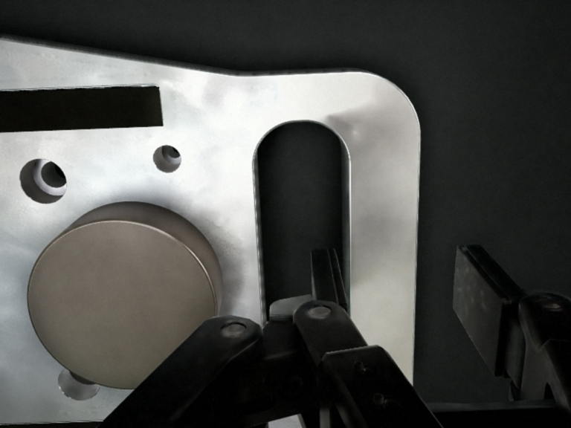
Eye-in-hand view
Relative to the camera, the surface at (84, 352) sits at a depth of 0.163m.
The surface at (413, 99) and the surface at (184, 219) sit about 0.083m from each other.
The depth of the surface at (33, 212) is 0.169m.
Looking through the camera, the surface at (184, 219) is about 0.169m away.
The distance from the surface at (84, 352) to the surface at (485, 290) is 0.114m.
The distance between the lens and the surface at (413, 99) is 0.180m.
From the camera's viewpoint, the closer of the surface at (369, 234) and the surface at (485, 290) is the surface at (485, 290).
